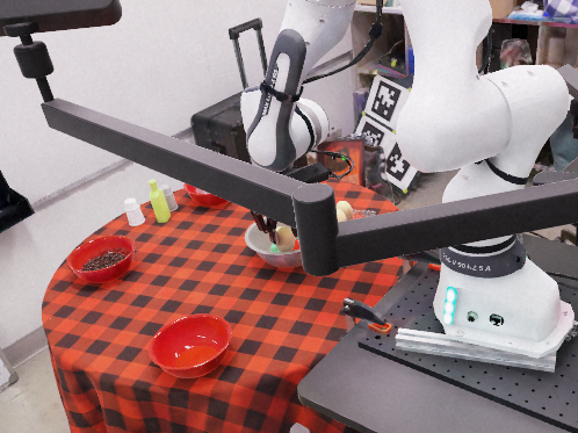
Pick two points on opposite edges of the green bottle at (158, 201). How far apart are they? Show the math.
Physical size ~ 12.4 cm
Opposite edges: (151, 180), (165, 222)
Size in pixels = sqrt((165 - 151)**2 + (222 - 180)**2) = 44 px
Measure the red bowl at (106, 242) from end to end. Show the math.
Physical size ~ 16.2 cm
Opposite edges: (67, 259), (133, 259)
Size in pixels = 133 - 67 = 66 px
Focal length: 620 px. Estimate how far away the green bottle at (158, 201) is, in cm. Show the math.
Depth = focal length * physical size / size in pixels = 620 * 12.4 / 44 = 174.7 cm
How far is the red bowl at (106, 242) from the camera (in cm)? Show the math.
Depth = focal length * physical size / size in pixels = 620 * 16.2 / 66 = 152.2 cm
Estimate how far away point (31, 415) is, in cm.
222.2
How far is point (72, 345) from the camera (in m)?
1.322
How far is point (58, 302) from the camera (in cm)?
145.8
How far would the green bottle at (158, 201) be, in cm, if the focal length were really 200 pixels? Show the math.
Depth = focal length * physical size / size in pixels = 200 * 12.4 / 44 = 56.4 cm
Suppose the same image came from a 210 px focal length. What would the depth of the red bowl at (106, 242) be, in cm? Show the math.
Depth = focal length * physical size / size in pixels = 210 * 16.2 / 66 = 51.5 cm
